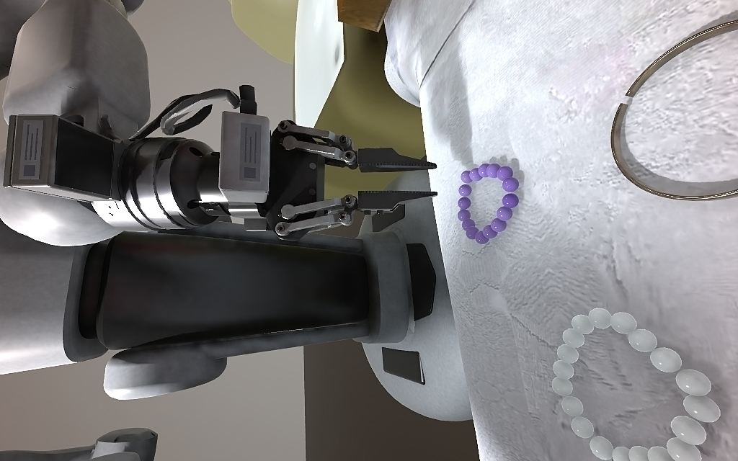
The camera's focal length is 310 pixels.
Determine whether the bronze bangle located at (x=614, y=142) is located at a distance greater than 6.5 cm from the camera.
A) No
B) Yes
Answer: B
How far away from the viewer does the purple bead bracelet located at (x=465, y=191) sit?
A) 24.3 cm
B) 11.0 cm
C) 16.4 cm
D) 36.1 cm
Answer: A
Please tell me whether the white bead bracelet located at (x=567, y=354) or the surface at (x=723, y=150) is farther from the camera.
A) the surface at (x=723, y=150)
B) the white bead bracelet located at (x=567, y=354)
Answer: B
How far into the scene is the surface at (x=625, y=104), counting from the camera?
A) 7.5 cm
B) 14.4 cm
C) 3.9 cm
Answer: B
